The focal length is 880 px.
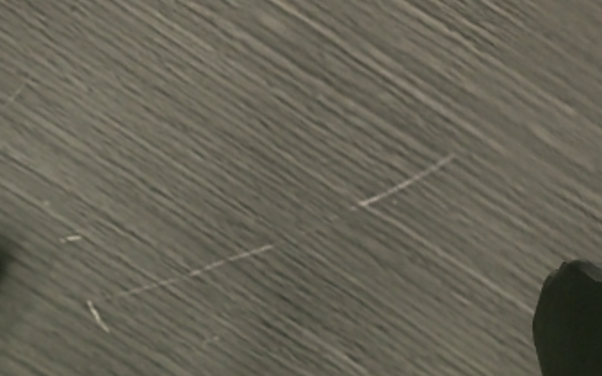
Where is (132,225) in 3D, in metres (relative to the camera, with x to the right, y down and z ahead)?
(-0.039, 0.009, 0.199)

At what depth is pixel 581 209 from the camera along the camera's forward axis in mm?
226

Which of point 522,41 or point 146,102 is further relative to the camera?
point 522,41

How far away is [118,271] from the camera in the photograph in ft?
0.64

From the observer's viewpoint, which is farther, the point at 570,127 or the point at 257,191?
the point at 570,127

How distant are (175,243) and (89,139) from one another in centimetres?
3.1

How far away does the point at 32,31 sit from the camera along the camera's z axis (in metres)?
0.20

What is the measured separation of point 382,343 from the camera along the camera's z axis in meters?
0.21

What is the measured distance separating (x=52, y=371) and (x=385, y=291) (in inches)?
3.10

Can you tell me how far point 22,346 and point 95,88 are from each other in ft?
0.20

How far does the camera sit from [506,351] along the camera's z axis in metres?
0.21

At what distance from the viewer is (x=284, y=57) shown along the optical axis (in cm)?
21.7

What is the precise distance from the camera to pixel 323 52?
0.22 m

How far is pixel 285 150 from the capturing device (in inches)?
8.33

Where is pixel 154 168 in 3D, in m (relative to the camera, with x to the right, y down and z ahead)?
(-0.034, -0.005, 0.203)

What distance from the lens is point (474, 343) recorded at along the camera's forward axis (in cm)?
21.1

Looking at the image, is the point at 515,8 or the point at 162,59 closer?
the point at 162,59

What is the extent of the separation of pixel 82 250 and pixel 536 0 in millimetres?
135

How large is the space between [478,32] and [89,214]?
0.361ft

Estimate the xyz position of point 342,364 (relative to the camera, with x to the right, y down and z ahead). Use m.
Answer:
(0.010, 0.041, 0.203)

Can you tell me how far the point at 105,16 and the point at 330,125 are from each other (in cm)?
6.0
